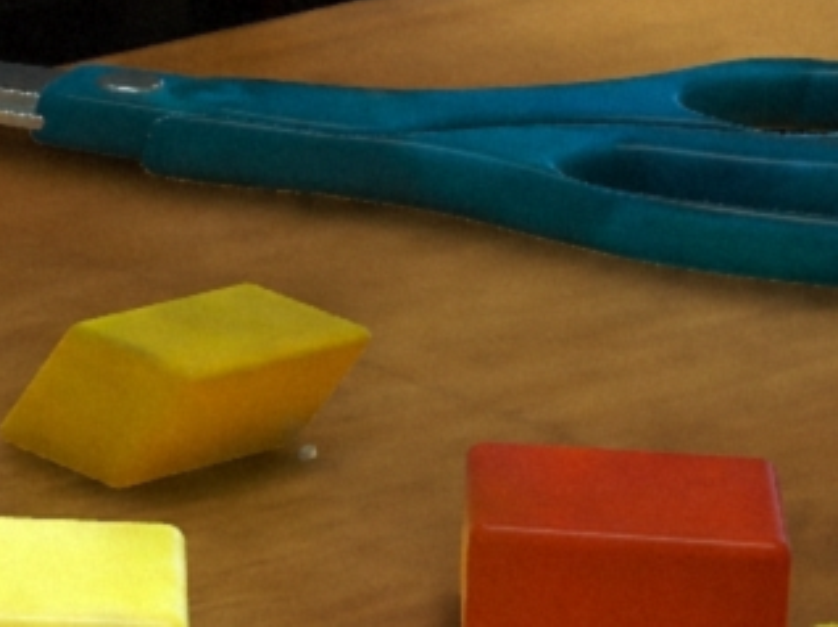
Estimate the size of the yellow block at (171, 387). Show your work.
Real span ≈ 4.3 cm
Endpoints: (0, 430), (368, 338)
Apparent span = √((368 − 0)² + (430 − 338)²) = 379 px
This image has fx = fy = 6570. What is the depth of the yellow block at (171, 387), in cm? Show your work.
Distance = focal length × real span / apparent span = 6570 × 4.3 / 379 = 74.5 cm
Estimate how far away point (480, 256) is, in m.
0.822
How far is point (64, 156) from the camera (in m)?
0.857
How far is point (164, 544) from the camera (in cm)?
63.8
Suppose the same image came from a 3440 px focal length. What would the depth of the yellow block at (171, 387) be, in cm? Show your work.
Distance = focal length × real span / apparent span = 3440 × 4.3 / 379 = 39.0 cm
